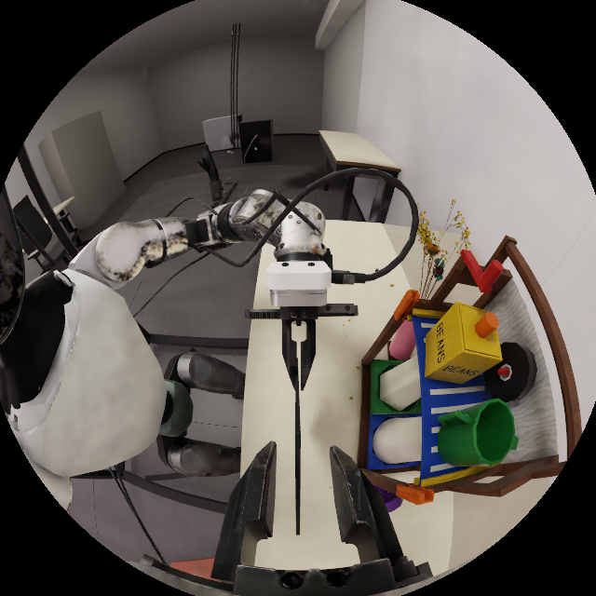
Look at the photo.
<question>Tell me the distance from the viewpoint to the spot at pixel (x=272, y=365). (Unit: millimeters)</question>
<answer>392 millimeters</answer>
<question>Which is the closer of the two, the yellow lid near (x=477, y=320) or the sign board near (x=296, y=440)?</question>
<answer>the sign board</answer>
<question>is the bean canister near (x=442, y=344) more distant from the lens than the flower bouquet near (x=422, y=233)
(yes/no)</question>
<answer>no</answer>
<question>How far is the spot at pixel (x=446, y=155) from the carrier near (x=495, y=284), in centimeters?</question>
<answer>93.1 centimeters</answer>
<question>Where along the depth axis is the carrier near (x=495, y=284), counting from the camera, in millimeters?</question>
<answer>173 millimeters</answer>
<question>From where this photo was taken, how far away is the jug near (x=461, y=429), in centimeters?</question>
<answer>12.0 centimeters</answer>
